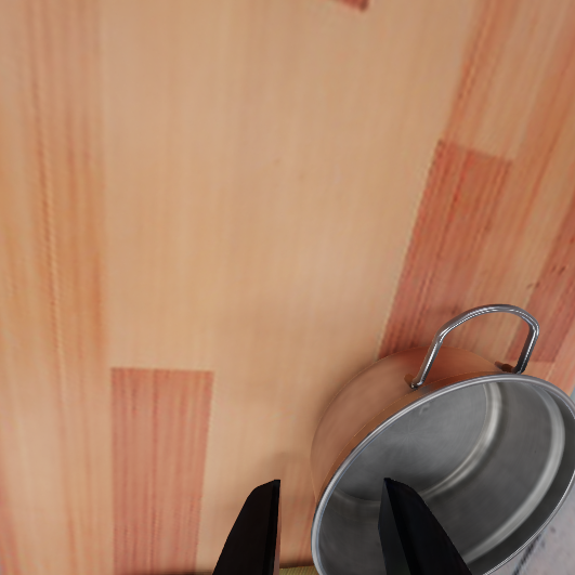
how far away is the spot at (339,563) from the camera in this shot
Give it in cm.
8.6 centimetres.

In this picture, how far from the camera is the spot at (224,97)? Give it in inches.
2.7 inches.

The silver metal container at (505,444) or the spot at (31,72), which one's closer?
The spot at (31,72).

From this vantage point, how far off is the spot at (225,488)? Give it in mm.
104 millimetres.

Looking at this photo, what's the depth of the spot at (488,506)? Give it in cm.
10.2 centimetres.

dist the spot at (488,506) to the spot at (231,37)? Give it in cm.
19.2 centimetres.

